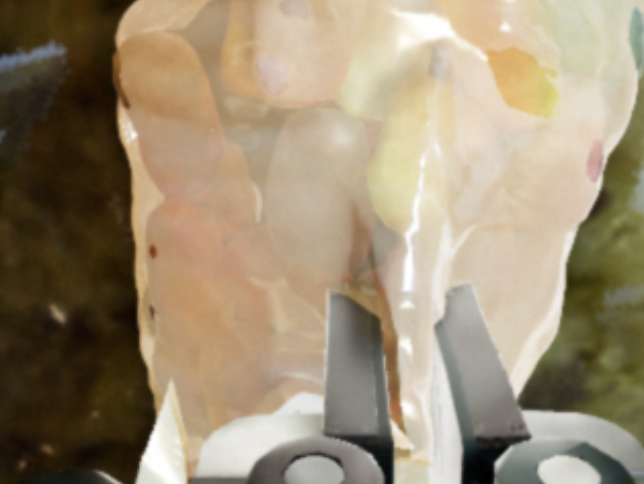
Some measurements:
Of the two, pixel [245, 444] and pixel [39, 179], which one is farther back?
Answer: pixel [39, 179]
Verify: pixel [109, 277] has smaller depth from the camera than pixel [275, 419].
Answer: No.
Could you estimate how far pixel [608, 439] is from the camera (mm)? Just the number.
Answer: 76
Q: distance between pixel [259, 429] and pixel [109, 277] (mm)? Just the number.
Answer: 64
